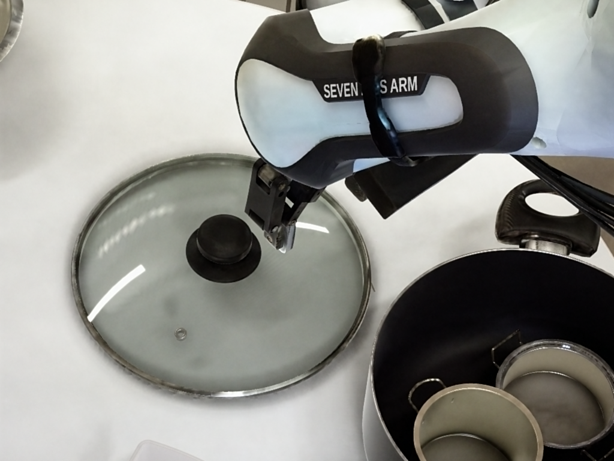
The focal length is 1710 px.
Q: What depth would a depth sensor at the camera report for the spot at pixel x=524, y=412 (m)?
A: 1.28 m
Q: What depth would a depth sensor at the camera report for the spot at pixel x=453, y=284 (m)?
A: 1.34 m
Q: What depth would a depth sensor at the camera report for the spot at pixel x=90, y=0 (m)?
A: 1.59 m
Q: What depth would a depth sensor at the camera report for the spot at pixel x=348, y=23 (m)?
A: 0.94 m
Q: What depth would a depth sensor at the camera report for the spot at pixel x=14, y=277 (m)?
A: 1.40 m
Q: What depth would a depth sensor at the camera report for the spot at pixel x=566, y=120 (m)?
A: 0.78 m
